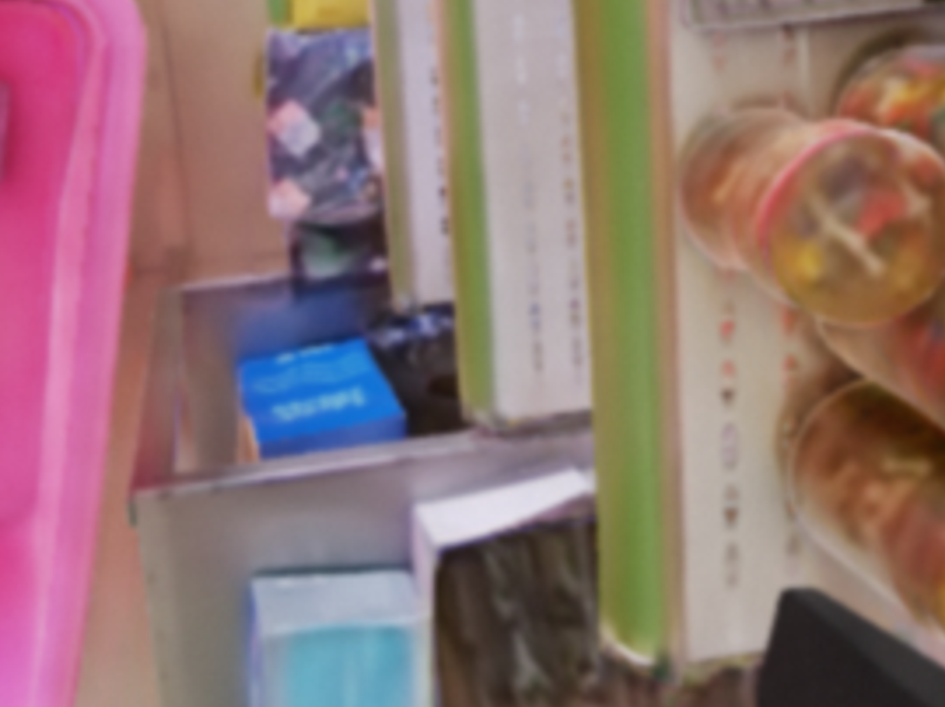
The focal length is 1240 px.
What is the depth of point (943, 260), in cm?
38.0
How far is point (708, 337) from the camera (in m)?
0.46
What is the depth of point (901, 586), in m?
0.40
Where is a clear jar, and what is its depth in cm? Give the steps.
Position in the image: (887, 201)
Edge pixels: (795, 307), (842, 119)
Size in the image = sqrt((842 - 795)^2 + (307 - 119)^2) = 194 px
Real size ≈ 6.2 cm
Distance = focal length * real size / size in the image = 1240 * 6.2 / 194 = 39.6 cm
